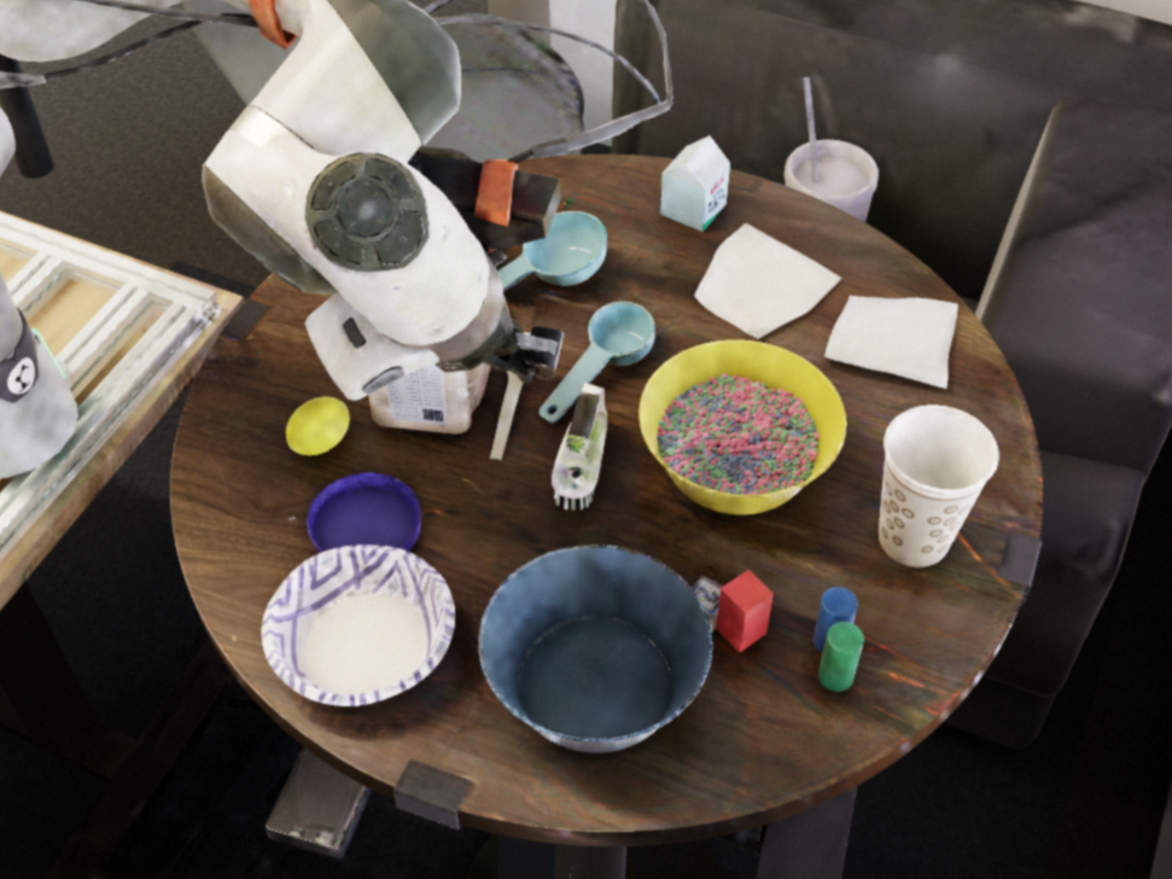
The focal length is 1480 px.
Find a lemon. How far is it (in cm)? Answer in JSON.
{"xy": [305, 425], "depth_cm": 127.3}
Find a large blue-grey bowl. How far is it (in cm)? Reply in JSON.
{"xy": [578, 651], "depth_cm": 118.0}
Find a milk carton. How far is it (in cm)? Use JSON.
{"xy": [697, 178], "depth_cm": 145.5}
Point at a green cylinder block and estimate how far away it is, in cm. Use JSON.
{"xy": [832, 665], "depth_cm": 113.8}
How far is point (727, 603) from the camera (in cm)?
115.8
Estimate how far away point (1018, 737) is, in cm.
221.9
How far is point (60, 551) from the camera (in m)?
2.542
